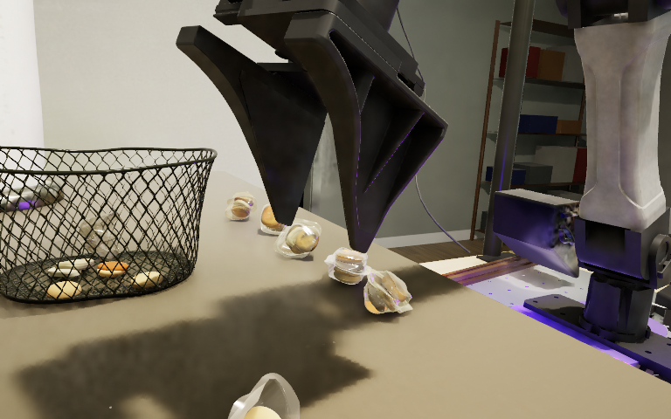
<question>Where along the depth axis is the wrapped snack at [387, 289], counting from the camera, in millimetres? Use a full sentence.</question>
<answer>The camera is separated from the wrapped snack at [387, 289] by 357 millimetres.</answer>
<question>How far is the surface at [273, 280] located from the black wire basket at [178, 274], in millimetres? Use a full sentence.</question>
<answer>The Euclidean distance from the surface at [273, 280] to the black wire basket at [178, 274] measures 83 millimetres.</answer>
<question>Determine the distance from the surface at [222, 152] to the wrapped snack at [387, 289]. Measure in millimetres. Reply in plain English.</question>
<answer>Straight-line distance, the surface at [222, 152] to the wrapped snack at [387, 289]: 1374 millimetres.</answer>
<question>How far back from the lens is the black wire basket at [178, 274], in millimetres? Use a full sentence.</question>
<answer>In this image, the depth of the black wire basket at [178, 274] is roughly 422 millimetres.</answer>
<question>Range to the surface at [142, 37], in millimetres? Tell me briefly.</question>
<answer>The surface at [142, 37] sits 1452 millimetres from the camera.</answer>
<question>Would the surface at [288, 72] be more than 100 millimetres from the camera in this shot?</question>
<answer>yep</answer>
